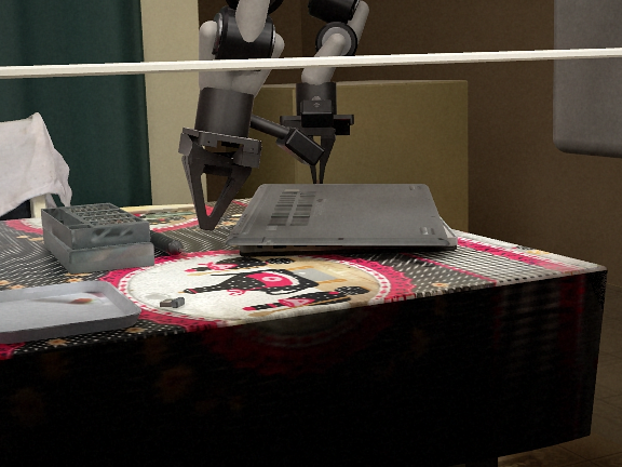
Relative to the camera, the dark grey bit tray at column 135, row 230 is deeper than the light grey flat tray at column 38, row 309 by 17.8 cm.
Looking at the spot at pixel column 563, row 267 and the spot at pixel column 53, row 32, the one further back is the spot at pixel column 53, row 32.
The estimated depth of the dark grey screwdriver at column 160, row 241 from the camera is 108.8 cm.
The spot at pixel column 7, row 84 is farther from the camera than the spot at pixel column 230, row 48 by 139.3 cm.
The range from the camera to the spot at pixel column 30, row 79 is 237.4 cm.
In this image, the depth of the spot at pixel column 458, row 408 is roughly 91.2 cm.
Taking depth into account, the dark grey screwdriver at column 160, row 241 and the light grey flat tray at column 38, row 309 are 26.8 cm apart.
From the lens, the spot at pixel column 589, row 389 is about 97.6 cm away.
